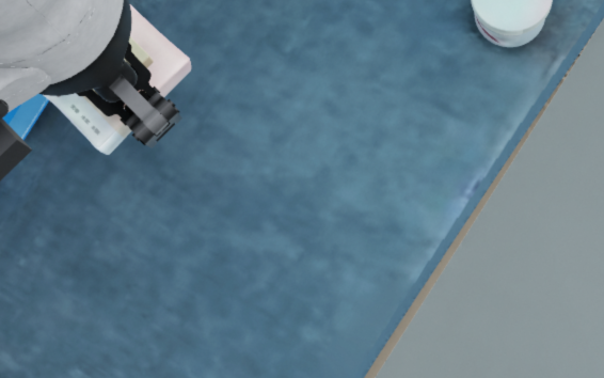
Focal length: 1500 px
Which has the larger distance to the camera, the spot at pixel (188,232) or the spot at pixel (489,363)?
the spot at pixel (489,363)
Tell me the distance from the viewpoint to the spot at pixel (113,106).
82.2 centimetres
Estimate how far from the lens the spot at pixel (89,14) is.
67.8 centimetres
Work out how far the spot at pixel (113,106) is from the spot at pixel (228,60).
22.2 centimetres
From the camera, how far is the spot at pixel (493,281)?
172.6 centimetres
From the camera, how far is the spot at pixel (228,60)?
103.3 centimetres
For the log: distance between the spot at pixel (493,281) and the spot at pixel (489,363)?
9.4 centimetres
